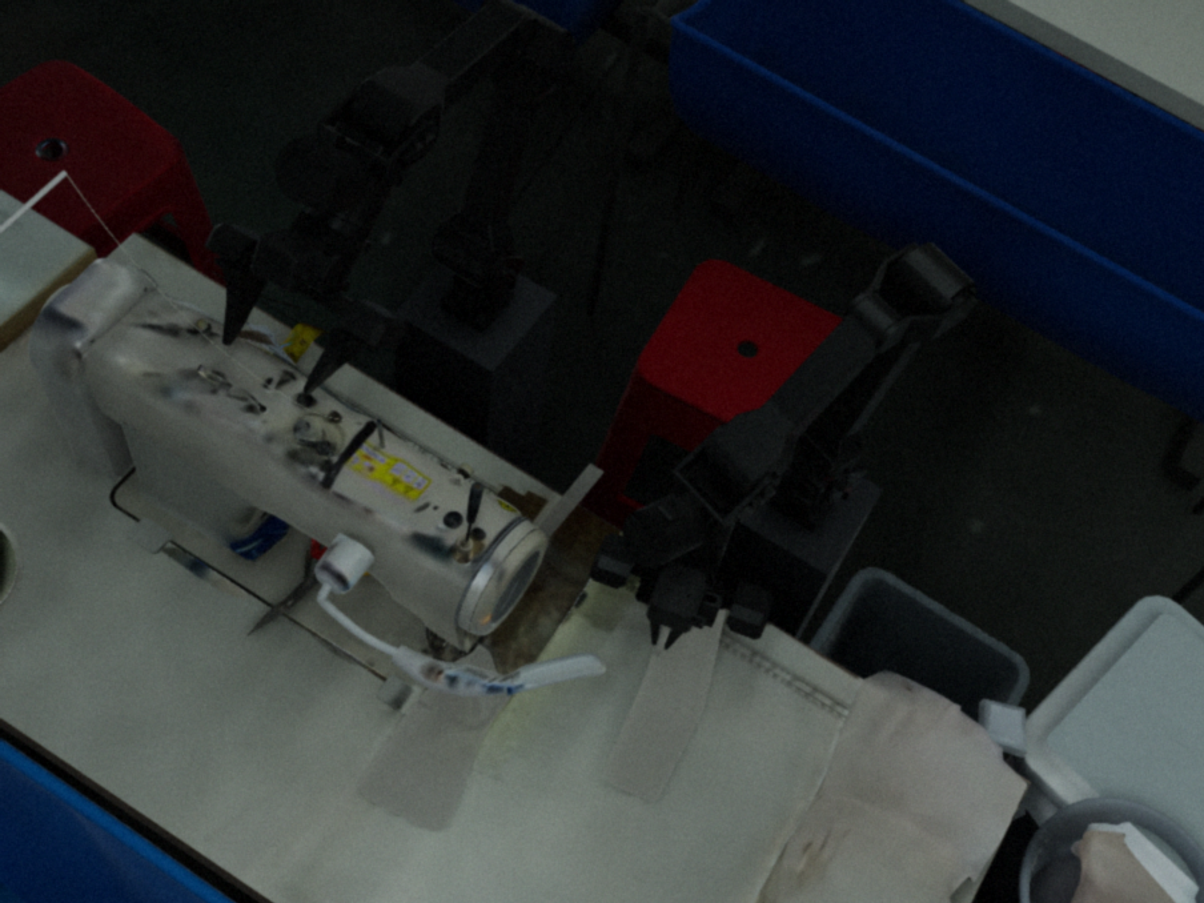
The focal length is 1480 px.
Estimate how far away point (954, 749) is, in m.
1.587
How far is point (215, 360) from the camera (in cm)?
141.6
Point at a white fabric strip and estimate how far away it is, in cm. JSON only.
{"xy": [553, 524], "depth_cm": 165.0}
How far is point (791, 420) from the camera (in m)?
1.395
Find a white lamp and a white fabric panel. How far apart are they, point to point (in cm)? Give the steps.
White lamp: at (330, 566), depth: about 134.2 cm
White fabric panel: at (650, 767), depth: about 153.2 cm
Difference across the image: about 35.8 cm
Depth difference = 153.2 - 134.2 = 19.0 cm
Distance = sqrt(difference across the image^2 + depth difference^2) = sqrt(35.8^2 + 19.0^2) = 40.5 cm
